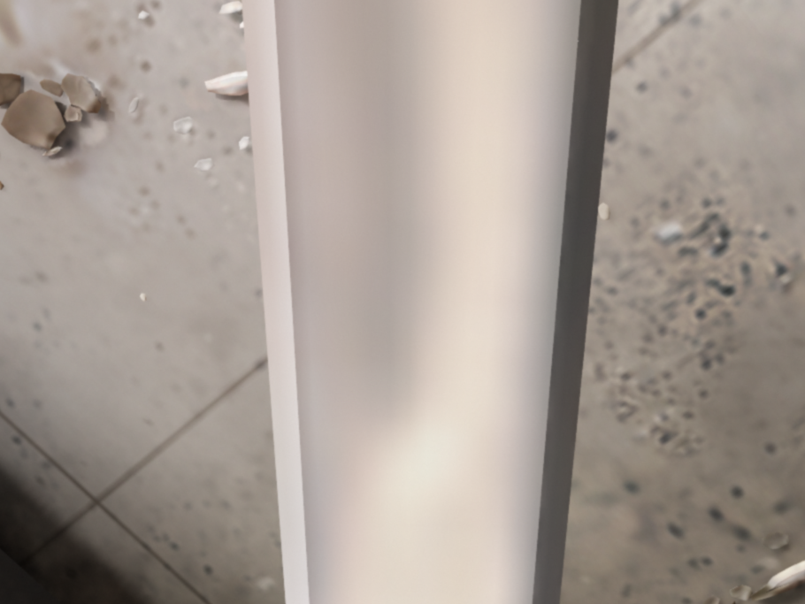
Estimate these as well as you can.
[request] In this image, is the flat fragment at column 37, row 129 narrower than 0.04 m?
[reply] yes
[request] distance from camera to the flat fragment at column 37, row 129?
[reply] approx. 419 mm
